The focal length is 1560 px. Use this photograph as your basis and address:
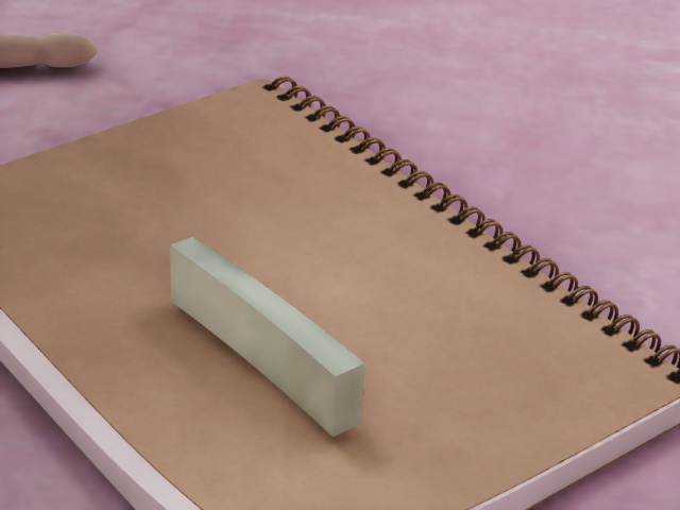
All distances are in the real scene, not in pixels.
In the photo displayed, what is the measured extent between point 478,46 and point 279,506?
27.6 cm

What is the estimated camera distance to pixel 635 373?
431mm

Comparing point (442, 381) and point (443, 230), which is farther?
point (443, 230)

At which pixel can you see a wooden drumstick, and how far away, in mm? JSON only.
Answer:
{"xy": [18, 46], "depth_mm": 571}

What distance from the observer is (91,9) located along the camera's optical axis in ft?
2.038

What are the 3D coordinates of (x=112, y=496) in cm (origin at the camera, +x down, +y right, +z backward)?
(6.2, -5.9, -40.2)

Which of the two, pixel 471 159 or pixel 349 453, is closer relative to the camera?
pixel 349 453

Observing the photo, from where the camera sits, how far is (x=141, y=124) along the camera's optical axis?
531 mm

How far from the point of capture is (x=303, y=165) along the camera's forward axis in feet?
1.683

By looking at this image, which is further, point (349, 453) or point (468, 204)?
point (468, 204)

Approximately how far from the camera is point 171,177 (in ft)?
1.656

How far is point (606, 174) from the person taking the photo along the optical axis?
532 millimetres

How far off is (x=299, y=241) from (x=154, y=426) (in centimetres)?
9.3

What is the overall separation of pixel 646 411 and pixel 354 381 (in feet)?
0.272

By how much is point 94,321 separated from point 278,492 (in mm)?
92

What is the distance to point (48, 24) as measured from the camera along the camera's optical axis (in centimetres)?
60.9

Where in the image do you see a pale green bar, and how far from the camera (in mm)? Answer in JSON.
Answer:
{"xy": [338, 403], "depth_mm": 393}

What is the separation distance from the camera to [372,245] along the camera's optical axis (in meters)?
0.477

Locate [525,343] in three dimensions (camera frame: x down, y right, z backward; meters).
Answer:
(0.025, 0.052, -0.440)
